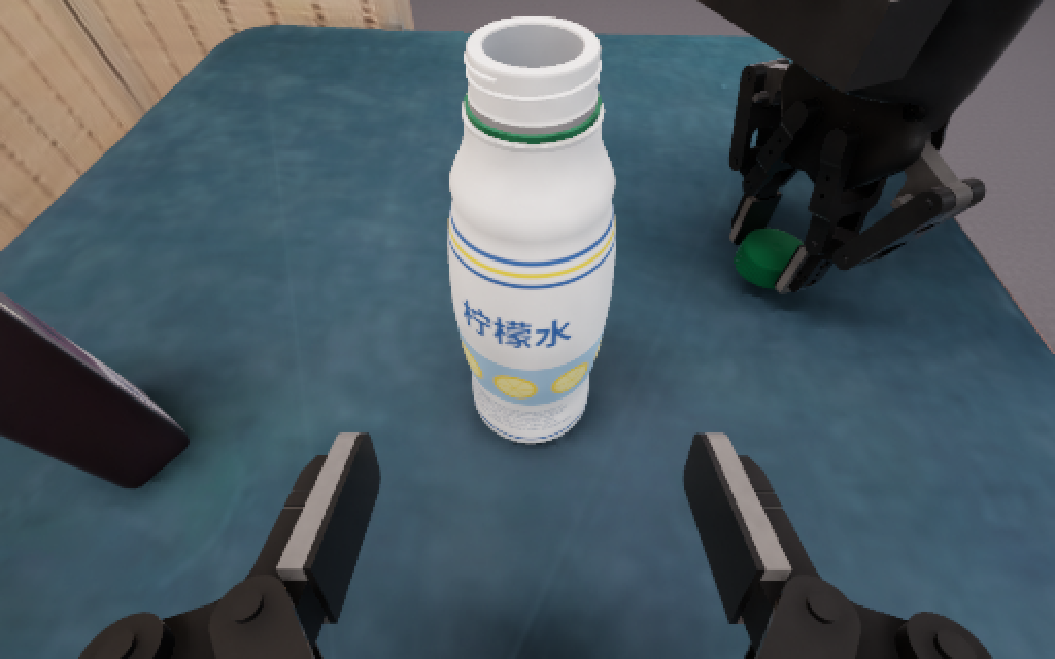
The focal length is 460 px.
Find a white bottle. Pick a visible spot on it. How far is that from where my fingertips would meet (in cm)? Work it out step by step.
Where the fingertips would meet: at (531, 439), depth: about 12.9 cm
White bottle: at (524, 116), depth: about 11.3 cm
Ahead = object depth - fingertip depth = 11.3 - 12.9 = -1.6 cm
Right of the fingertips: about -0.2 cm
Down from the fingertips: about -8.4 cm
Total distance = sqrt(ahead^2 + right^2 + down^2) = sqrt((-1.6)^2 + (-0.2)^2 + (-8.4)^2) = 8.6 cm
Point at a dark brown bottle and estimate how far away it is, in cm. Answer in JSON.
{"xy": [54, 392], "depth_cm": 18.3}
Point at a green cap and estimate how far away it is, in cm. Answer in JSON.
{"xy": [763, 246], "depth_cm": 29.8}
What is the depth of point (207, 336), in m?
0.29
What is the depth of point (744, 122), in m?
0.27
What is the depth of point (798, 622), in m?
0.08
